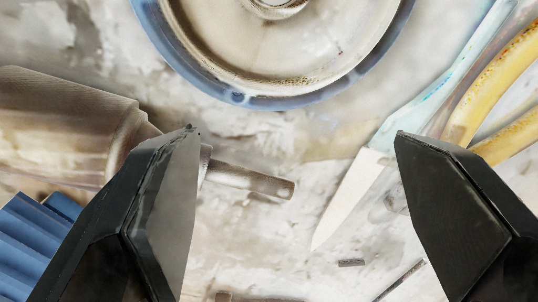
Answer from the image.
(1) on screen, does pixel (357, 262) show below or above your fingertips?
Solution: Below
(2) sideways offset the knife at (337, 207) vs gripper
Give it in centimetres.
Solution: 3.5 cm right
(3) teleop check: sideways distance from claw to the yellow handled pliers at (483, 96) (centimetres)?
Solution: 9.5 cm right
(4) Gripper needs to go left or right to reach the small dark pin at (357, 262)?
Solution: Right
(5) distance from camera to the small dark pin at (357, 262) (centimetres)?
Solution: 22.3 cm
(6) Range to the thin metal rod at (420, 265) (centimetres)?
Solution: 22.5 cm
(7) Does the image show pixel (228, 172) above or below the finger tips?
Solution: Below
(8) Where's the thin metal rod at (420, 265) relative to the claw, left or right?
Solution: Right
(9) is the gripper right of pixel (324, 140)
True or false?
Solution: False
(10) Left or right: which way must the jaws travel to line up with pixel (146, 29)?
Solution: Left
